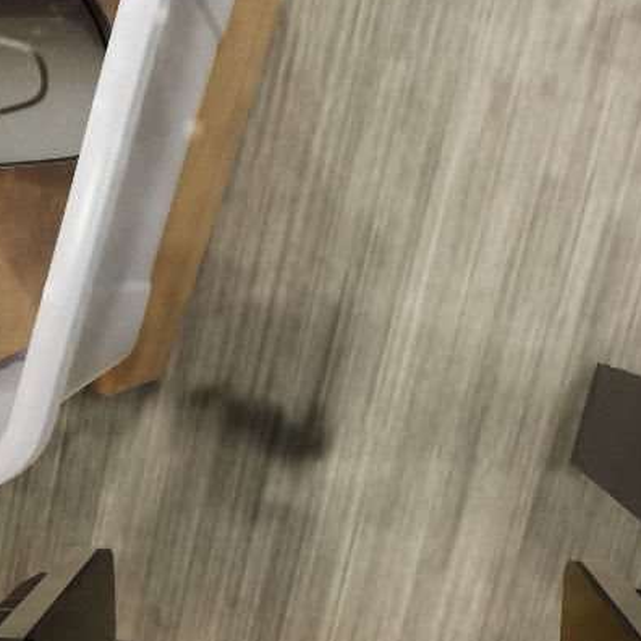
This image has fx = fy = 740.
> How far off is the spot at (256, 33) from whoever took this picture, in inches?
36.7
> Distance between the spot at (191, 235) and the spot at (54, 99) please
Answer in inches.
14.3
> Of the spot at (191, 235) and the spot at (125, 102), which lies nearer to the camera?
spot at (125, 102)
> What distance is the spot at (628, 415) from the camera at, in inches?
33.5
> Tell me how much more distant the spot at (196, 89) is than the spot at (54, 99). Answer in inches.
7.1
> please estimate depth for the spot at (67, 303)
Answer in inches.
19.8
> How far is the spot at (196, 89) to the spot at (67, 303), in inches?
13.5
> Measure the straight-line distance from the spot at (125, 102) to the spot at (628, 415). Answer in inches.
25.5
